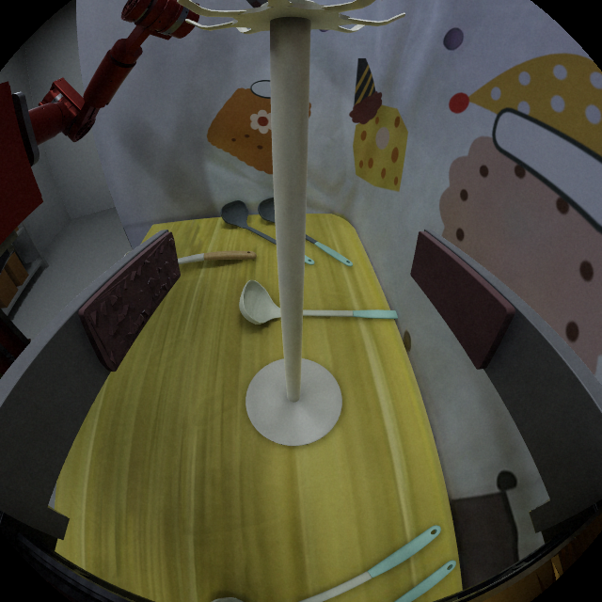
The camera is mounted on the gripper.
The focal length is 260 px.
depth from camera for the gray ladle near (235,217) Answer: ~0.706 m
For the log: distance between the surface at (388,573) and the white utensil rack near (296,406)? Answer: ~0.279 m
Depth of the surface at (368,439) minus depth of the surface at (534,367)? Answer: ~0.286 m
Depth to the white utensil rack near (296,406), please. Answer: ~0.347 m
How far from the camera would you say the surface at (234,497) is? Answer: ~0.266 m
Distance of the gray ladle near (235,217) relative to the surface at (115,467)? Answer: ~0.666 m
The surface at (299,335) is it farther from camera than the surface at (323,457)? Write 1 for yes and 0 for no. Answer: 0
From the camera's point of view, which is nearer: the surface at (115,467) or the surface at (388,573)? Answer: the surface at (388,573)
